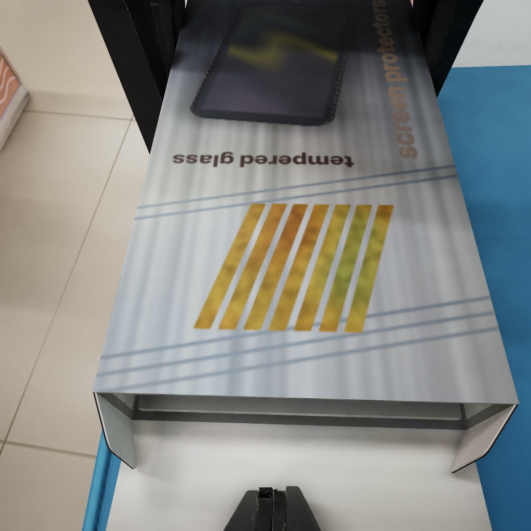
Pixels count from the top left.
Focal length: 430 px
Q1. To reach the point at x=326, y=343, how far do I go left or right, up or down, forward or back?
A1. right 0.4 inches, up 1.3 inches and forward 0.4 inches

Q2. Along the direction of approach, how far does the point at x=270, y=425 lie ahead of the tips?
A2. 0.8 inches

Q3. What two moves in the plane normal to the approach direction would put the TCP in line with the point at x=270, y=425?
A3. left 0.0 inches and up 0.3 inches

